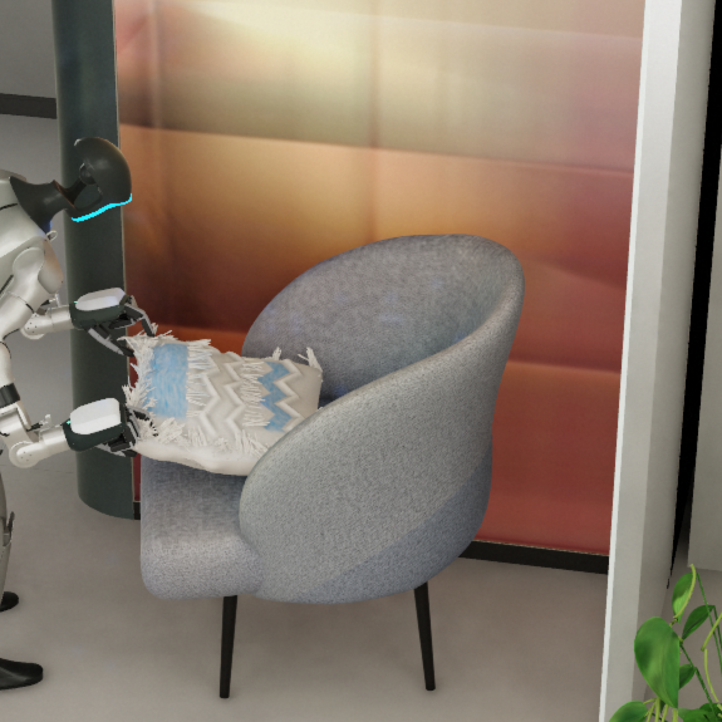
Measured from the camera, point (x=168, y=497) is 4.32 m away.
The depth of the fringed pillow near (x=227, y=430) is 4.27 m.
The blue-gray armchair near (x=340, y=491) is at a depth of 4.15 m.
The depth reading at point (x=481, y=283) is 4.41 m.
